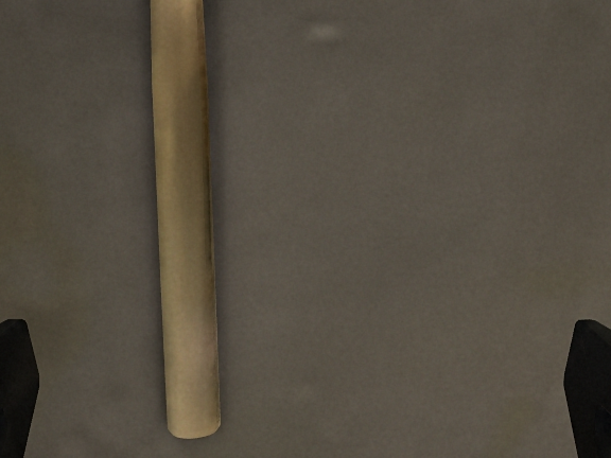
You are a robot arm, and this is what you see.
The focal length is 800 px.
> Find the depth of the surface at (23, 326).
Maybe 130 millimetres.
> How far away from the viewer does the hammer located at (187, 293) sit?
The depth is 381 millimetres.
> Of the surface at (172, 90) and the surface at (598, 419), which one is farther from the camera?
The more distant is the surface at (172, 90).
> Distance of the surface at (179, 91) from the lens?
354 millimetres or so.
